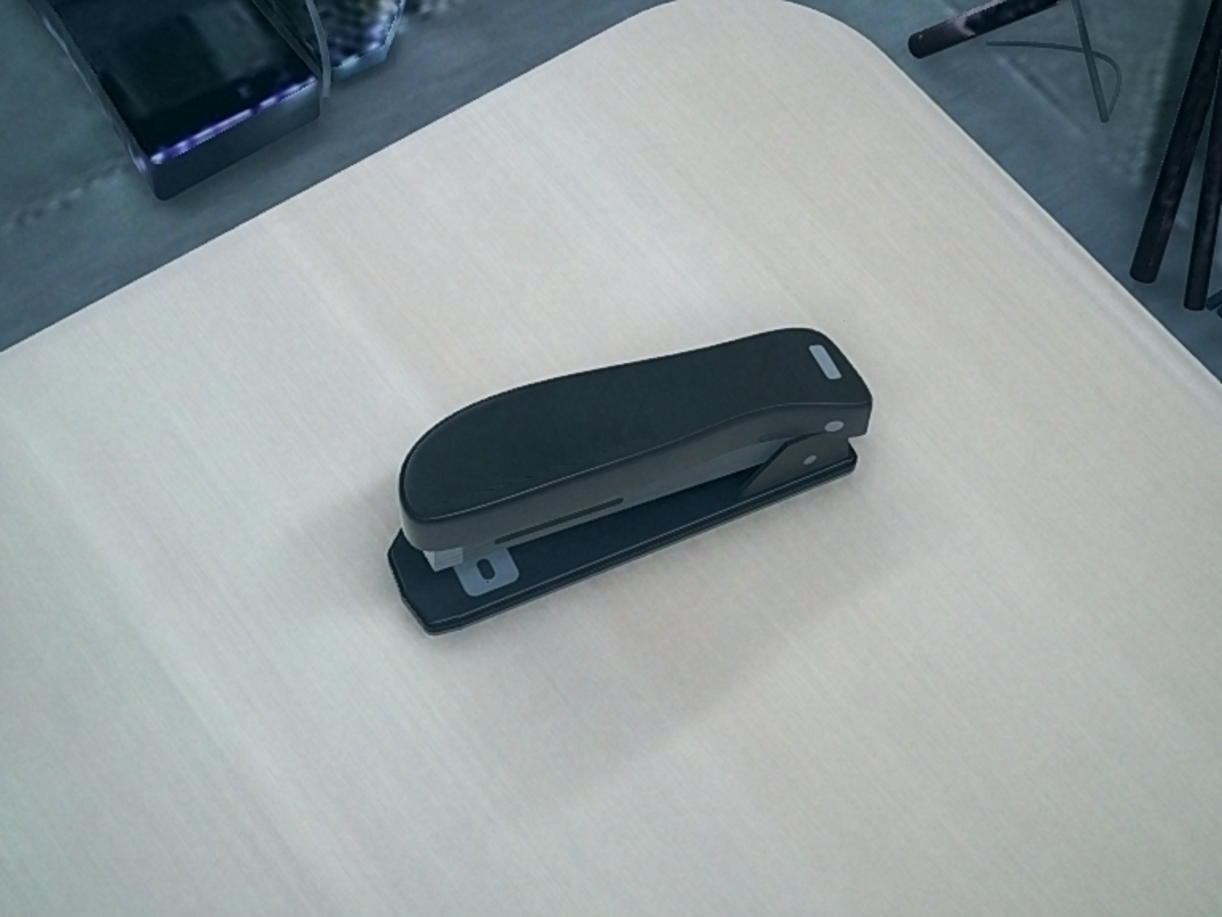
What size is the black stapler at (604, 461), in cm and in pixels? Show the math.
Physical span ≈ 12.2 cm
Opposite edges: (390, 547), (851, 363)
Span in pixels = √((851 − 390)² + (547 − 363)²) = 496 px
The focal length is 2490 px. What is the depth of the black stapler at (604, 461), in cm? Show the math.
Distance = focal length × physical span / span in pixels = 2490 × 12.2 / 496 = 61.2 cm
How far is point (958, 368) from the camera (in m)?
0.656
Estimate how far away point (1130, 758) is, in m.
0.596
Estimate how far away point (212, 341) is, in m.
0.653
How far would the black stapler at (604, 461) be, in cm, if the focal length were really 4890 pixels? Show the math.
Distance = focal length × physical span / span in pixels = 4890 × 12.2 / 496 = 120.3 cm
